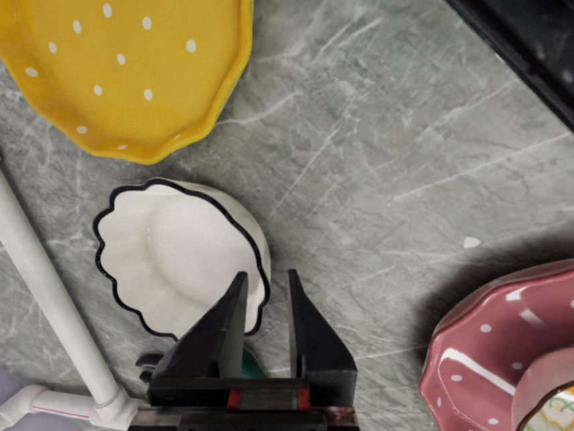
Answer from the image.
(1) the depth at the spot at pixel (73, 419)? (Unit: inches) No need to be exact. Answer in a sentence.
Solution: From the viewpoint of this photo, the spot at pixel (73, 419) is 16 in away.
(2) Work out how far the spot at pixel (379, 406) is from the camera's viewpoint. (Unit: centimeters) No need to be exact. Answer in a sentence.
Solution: From the viewpoint of this photo, the spot at pixel (379, 406) is 23 cm away.
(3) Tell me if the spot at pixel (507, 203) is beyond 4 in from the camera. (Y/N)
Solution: Y
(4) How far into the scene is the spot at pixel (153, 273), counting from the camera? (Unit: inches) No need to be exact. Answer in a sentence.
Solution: From the viewpoint of this photo, the spot at pixel (153, 273) is 9 in away.
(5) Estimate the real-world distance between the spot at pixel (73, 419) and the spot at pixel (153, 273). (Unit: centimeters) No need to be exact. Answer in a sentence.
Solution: Measured in 3D, the distance from the spot at pixel (73, 419) to the spot at pixel (153, 273) is 42 cm.
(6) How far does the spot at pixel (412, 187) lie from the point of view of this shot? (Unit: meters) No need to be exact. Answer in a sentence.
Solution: In this image, the depth of the spot at pixel (412, 187) is roughly 0.17 m.
